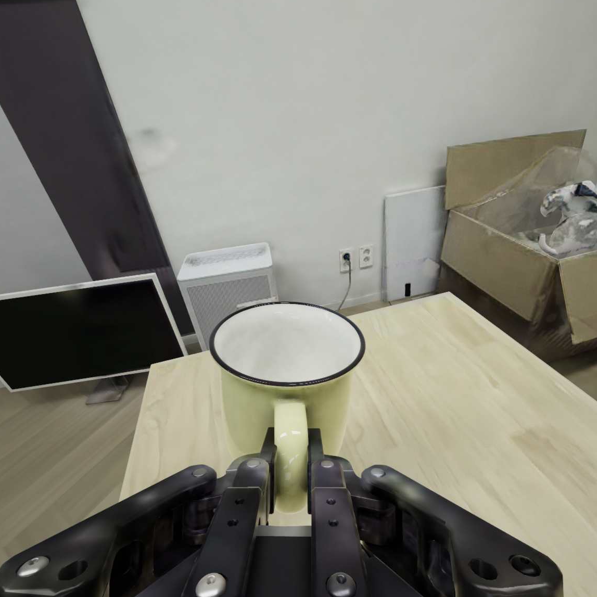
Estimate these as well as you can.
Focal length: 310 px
Q1. The flat white box at 416,254 from the screen at 103,326, distance?
(a) 267.3 centimetres
(b) 145.3 centimetres
A1. b

Q2. which is deeper the screen at 103,326 or the flat white box at 416,254
(a) the flat white box
(b) the screen
A2. a

Q3. Which one is more distant from the lens: the surface at 77,455 or the surface at 578,559?
(a) the surface at 77,455
(b) the surface at 578,559
A3. a

Q4. Figure out whether the surface at 307,535 or the surface at 218,260 is nearer the camera.
(a) the surface at 307,535
(b) the surface at 218,260
A4. a

